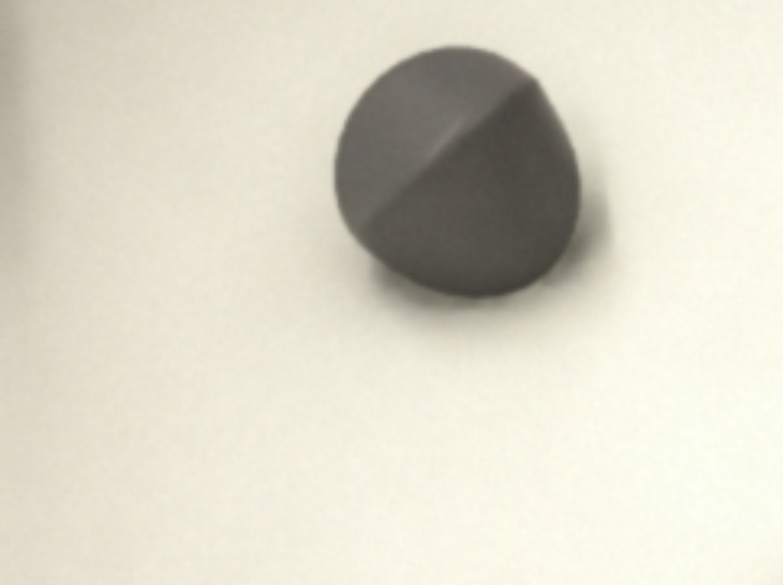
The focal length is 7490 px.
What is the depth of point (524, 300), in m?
1.222
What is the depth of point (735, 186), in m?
1.243
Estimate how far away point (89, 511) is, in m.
1.183
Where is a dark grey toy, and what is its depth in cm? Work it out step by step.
Pixel: (440, 199)
Endpoints: (458, 45), (458, 295)
Span in pixels = 295 - 45 = 250 px
Real span: about 4.1 cm
Depth = focal length * real span / span in pixels = 7490 * 4.1 / 250 = 122.8 cm
